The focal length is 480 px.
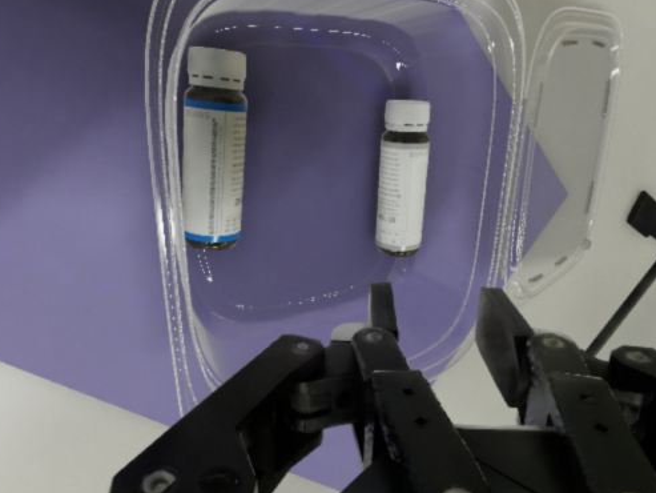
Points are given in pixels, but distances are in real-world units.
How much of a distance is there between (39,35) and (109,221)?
7.2cm

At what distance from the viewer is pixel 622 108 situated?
1.131ft

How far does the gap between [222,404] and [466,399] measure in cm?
30.5

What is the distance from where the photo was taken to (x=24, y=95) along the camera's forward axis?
6.90 inches

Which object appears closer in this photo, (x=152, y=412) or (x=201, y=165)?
(x=201, y=165)

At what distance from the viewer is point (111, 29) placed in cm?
18.1

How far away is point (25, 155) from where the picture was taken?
0.595 ft

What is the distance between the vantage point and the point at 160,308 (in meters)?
0.224

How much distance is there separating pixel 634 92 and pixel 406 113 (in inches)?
8.90

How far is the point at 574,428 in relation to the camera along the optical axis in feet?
0.281

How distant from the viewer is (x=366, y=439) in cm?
10.8

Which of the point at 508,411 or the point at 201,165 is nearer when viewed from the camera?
the point at 201,165

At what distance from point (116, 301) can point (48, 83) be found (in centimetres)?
9.1

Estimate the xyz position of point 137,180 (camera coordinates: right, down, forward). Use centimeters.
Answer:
(-7.9, -2.7, 20.2)

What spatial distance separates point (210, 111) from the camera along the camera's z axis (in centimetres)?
18.2

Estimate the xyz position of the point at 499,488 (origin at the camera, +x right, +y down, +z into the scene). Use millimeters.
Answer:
(29, 41, 82)

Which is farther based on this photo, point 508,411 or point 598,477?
point 508,411

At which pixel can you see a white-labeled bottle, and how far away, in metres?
(413, 165), 0.235 metres
